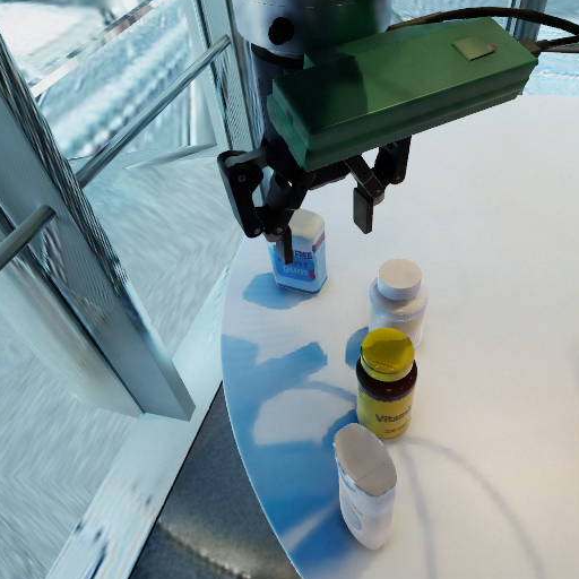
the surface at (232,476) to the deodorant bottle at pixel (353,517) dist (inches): 48.6
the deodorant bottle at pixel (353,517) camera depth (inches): 13.4
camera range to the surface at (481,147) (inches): 27.8
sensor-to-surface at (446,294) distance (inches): 20.4
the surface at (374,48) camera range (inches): 8.5
